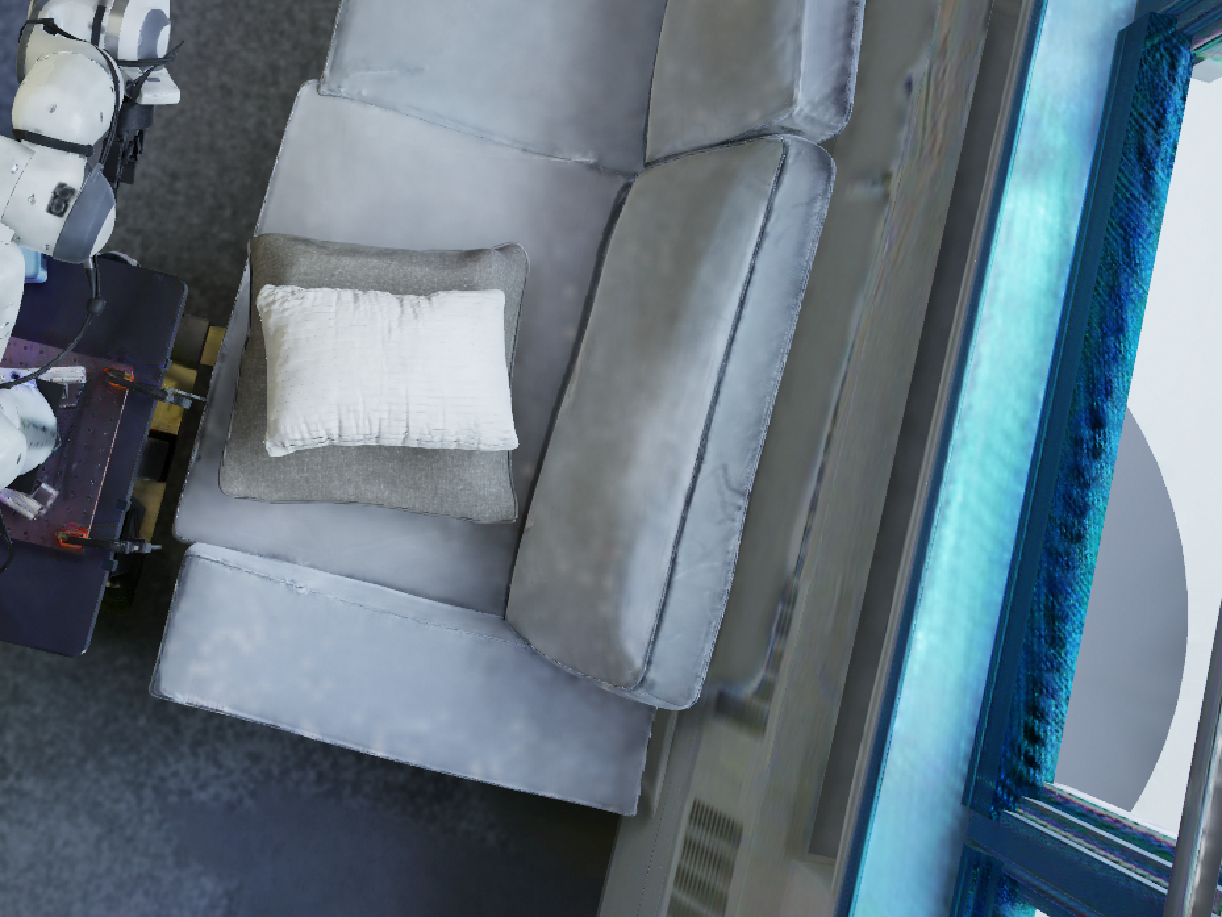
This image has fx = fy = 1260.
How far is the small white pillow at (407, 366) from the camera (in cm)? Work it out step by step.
Actual size ≈ 38.9 cm
Edges: (267, 370), (506, 364)
Size in the image = √((506 − 267)² + (370 − 364)²) = 239 px
Depth = focal length × actual size ÷ size in the image = 1260 × 38.9 ÷ 239 = 205.1 cm
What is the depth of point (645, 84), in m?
2.44
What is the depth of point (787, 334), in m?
1.97
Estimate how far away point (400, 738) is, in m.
2.16
